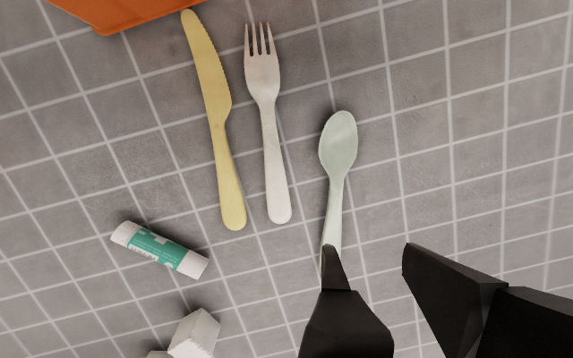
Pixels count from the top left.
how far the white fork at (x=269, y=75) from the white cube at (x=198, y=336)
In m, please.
They're about 0.236 metres apart.

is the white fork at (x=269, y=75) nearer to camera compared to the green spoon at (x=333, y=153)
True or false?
True

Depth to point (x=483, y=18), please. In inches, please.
Roughly 5.8 inches.

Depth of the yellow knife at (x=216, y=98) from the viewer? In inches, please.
It's 5.9 inches away.

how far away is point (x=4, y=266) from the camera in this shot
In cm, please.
Around 18.5 centimetres.

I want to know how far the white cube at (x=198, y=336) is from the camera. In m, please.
Depth: 0.178 metres.

